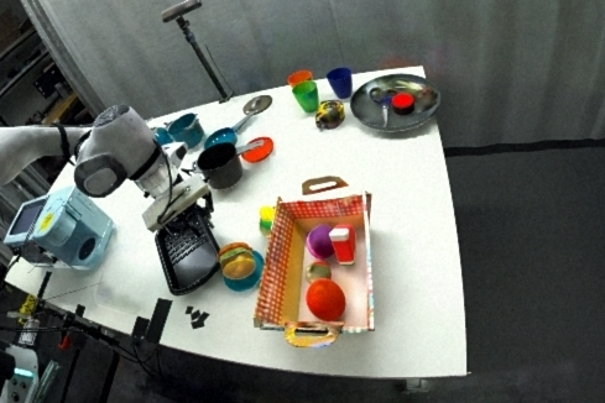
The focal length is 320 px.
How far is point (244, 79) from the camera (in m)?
1.420
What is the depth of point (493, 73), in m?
1.214
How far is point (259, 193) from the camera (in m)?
0.781
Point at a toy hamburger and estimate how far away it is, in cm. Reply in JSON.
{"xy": [238, 252], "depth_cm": 59.3}
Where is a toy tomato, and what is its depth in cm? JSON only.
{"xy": [329, 299], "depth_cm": 47.1}
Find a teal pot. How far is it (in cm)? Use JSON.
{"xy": [175, 127], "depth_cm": 102.3}
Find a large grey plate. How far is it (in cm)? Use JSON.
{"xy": [416, 89], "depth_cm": 87.4}
